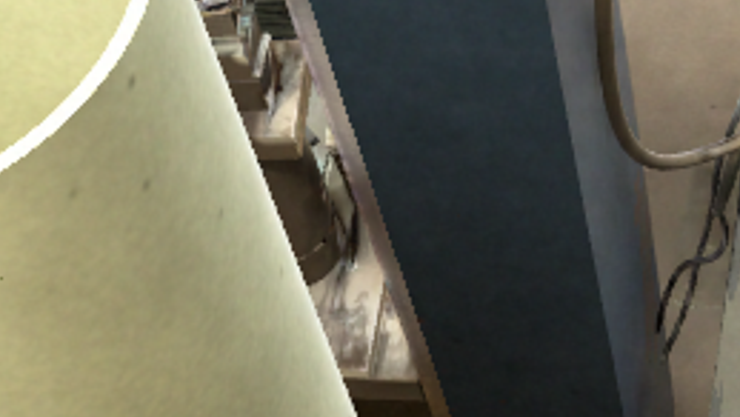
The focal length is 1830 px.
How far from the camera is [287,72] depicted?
2063 mm

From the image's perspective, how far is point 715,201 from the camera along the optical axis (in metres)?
2.37

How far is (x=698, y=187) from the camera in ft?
9.97

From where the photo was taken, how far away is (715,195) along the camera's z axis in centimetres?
239.1

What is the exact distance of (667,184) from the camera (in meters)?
3.06

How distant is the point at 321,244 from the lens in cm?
224.1

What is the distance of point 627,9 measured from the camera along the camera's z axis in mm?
3303

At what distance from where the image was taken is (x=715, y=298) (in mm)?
2904

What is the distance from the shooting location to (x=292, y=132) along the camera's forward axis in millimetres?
2007
